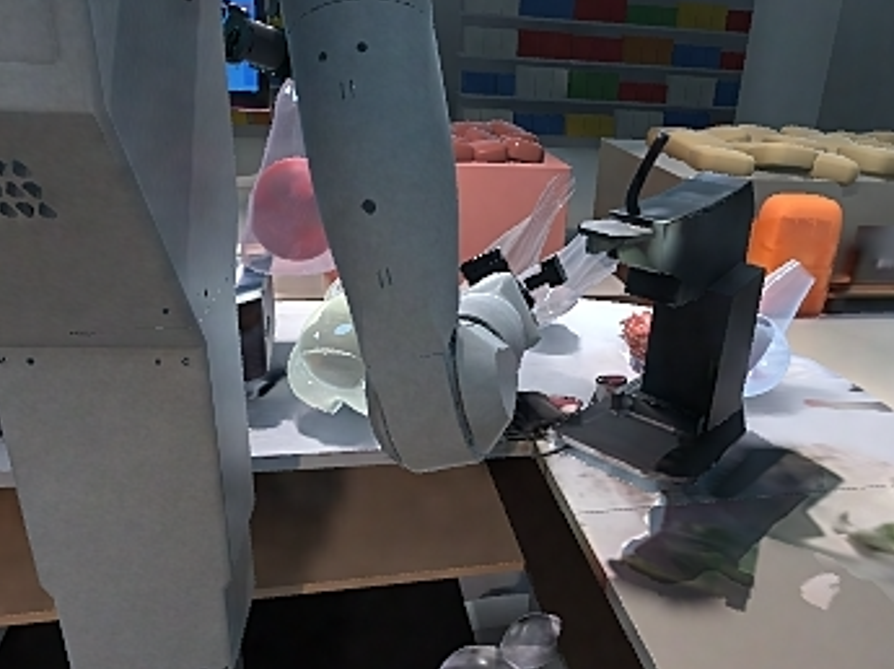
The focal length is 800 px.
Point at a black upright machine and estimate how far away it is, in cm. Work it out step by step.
Position in the image: (693, 403)
Edge pixels: (639, 476), (685, 182)
Apparent span = sqrt((685 - 639)^2 + (476 - 182)^2) = 298 px
Real span: about 40.5 cm
Distance = focal length * real span / apparent span = 800 * 40.5 / 298 = 108.7 cm
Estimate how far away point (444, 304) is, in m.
0.588
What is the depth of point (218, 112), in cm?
76.7
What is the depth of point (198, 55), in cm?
68.9
